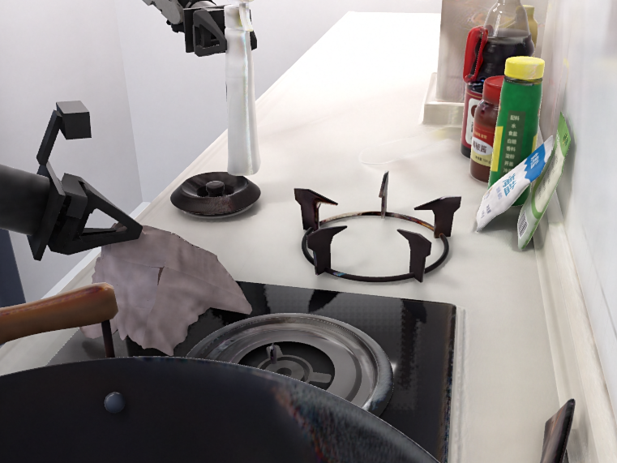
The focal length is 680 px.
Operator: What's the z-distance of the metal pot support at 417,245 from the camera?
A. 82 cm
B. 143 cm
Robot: A.
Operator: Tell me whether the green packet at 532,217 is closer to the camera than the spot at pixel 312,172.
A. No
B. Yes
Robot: B.
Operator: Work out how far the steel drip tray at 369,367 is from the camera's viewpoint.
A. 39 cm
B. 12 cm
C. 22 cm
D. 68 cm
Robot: D.
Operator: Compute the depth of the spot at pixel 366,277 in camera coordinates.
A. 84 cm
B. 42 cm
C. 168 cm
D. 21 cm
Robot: A.
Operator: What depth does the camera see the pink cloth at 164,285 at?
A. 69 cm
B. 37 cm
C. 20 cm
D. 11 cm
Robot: A.
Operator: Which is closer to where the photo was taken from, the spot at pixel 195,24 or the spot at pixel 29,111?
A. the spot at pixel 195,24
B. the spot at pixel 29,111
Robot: A.
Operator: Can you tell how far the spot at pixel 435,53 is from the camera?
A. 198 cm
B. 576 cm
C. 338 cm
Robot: A.
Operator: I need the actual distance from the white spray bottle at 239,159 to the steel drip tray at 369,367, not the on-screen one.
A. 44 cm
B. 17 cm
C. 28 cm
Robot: A.
